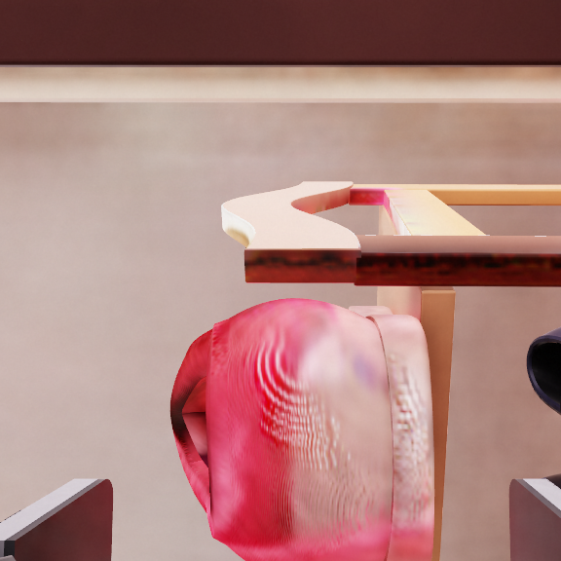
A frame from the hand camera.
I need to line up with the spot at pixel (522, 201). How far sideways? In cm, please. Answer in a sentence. Measured left/right from the fingertips, the spot at pixel (522, 201) sits 14.0 cm to the right.
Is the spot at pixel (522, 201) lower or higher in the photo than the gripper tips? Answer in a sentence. In the photo, the spot at pixel (522, 201) appears higher than the gripper tips.
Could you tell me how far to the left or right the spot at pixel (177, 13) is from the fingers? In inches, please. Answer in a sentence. Measured sideways from the fingers, the position of the spot at pixel (177, 13) is 4.7 in to the left.
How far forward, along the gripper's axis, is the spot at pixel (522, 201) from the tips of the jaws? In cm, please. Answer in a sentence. Depth-wise, along the approach, the spot at pixel (522, 201) lies in front of the fingers by 26.5 cm.
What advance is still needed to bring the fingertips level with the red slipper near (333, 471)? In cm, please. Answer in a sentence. In the pointing direction, the distance still to close between the jaws and the red slipper near (333, 471) is 2.5 cm.
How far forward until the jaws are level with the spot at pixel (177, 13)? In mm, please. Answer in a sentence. The forward distance from the fingertips along the gripper's pointing direction to the spot at pixel (177, 13) is 296 mm.
